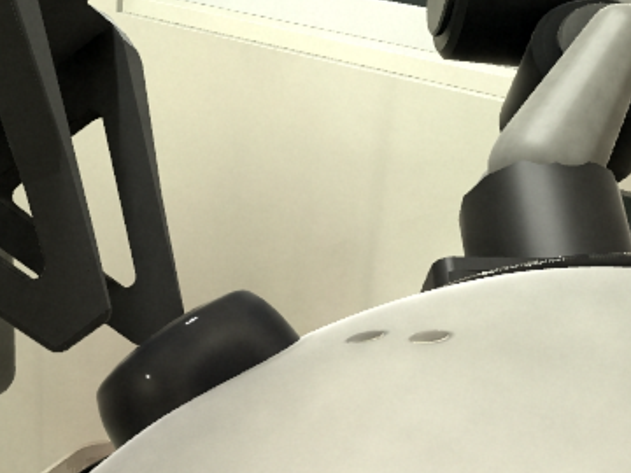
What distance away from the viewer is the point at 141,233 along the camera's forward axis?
12.38 inches

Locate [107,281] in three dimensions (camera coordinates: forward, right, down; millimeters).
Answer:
(314, -53, 11)

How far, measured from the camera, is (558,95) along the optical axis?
44.4 cm

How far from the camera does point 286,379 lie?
0.231m

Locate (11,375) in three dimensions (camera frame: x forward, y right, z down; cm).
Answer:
(92.5, -23.2, 10.6)

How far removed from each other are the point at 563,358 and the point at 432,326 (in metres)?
0.031

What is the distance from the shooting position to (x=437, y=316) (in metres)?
0.253

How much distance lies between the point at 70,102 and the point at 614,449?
183mm

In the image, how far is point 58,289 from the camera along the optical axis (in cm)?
24.5

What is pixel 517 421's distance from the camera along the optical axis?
0.653 ft

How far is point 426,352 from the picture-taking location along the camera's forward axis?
0.753ft

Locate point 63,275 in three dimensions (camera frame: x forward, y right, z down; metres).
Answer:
(0.245, -0.050, 0.008)

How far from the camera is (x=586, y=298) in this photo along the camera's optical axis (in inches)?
10.13

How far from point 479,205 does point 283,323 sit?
18.7 centimetres

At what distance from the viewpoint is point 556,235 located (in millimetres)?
417
